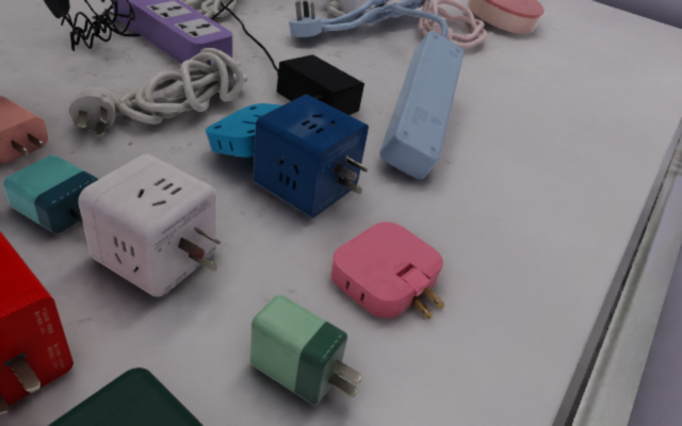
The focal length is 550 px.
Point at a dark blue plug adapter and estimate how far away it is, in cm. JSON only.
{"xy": [313, 149], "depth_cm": 37.1}
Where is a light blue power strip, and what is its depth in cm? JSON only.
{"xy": [424, 108], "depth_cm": 47.2}
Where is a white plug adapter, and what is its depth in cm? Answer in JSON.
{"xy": [160, 202], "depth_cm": 31.3}
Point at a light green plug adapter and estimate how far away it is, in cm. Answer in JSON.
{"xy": [299, 360], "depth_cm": 27.5}
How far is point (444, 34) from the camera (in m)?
0.566
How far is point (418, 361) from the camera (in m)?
0.324
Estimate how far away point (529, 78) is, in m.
0.649
